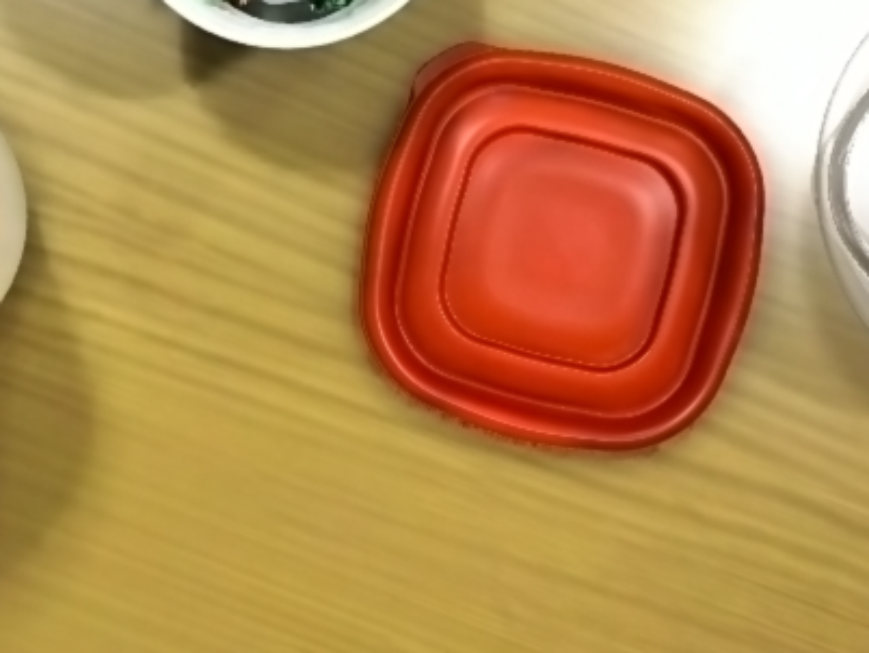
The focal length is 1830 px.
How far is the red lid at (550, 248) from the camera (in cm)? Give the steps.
Actual span ≈ 11.6 cm
Edges: (369, 203), (752, 298)
Span in pixels = √((752 − 369)² + (298 − 203)²) = 395 px
Distance from the camera = focal length × actual span / span in pixels = 1830 × 11.6 / 395 = 53.7 cm
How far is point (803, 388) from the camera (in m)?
0.550
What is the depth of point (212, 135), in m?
0.558
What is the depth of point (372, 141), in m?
0.557
